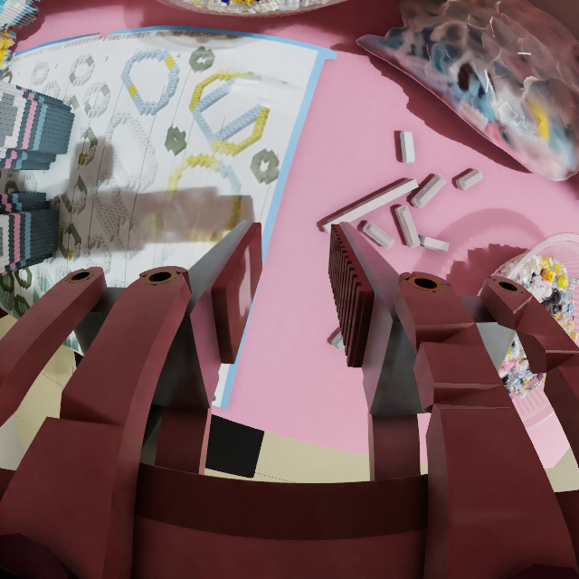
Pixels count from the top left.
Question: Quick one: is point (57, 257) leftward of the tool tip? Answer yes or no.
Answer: yes

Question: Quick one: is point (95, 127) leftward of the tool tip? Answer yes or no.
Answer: yes

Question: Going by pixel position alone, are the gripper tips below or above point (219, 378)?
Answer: above

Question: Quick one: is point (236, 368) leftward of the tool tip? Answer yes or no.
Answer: yes

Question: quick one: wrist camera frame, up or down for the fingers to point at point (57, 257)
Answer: down

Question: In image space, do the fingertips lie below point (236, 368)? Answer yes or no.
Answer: no

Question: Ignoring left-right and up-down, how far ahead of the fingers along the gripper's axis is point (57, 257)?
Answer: 0.064 meters

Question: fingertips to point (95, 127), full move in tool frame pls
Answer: 0.144 meters left, then 0.070 meters up, then 0.082 meters forward

